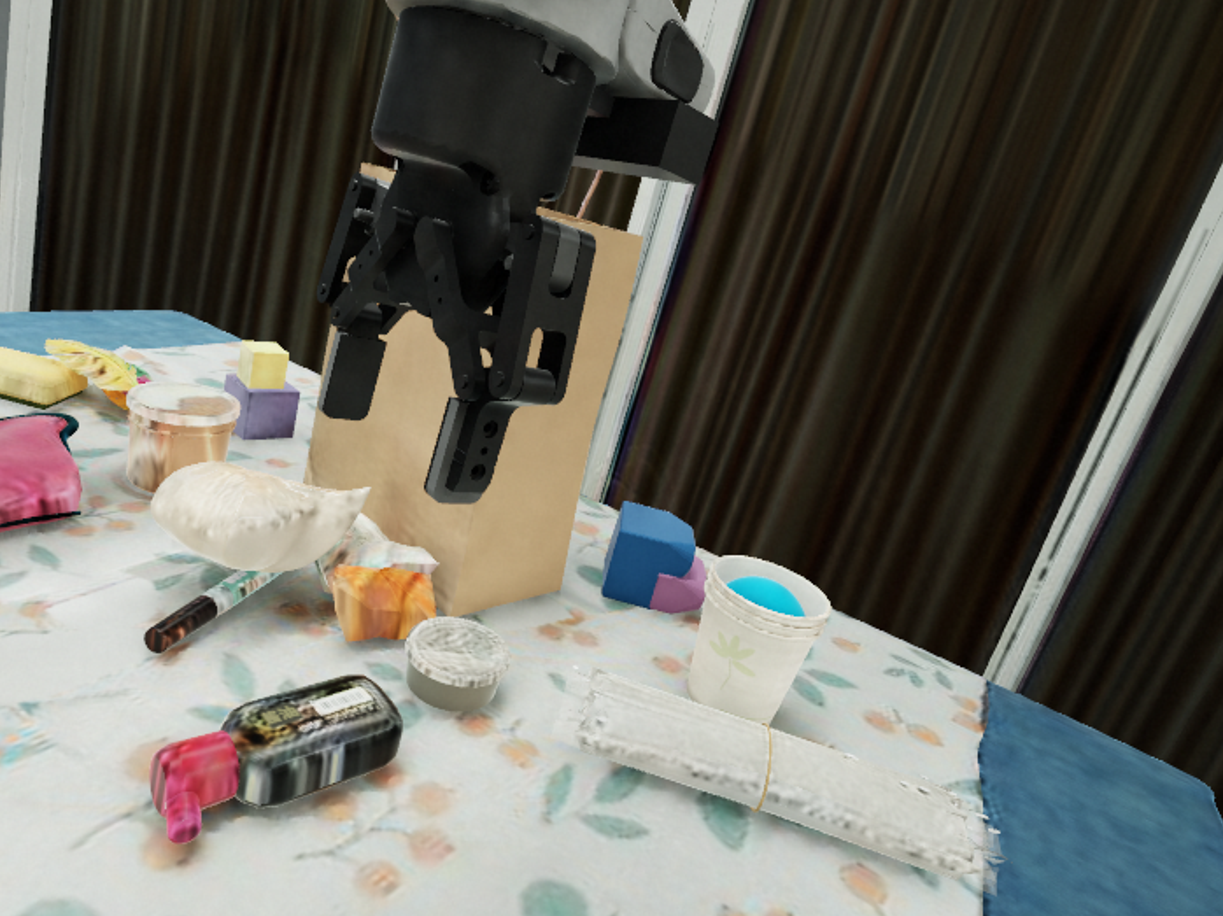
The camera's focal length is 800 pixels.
Side to side, the width of the dark bottle at x=319, y=717 is about 4.6 cm.
From the lens, the dark bottle at x=319, y=717 is about 36.4 cm away.
Lengthwise, the dark bottle at x=319, y=717 comes in at around 7.5 cm.
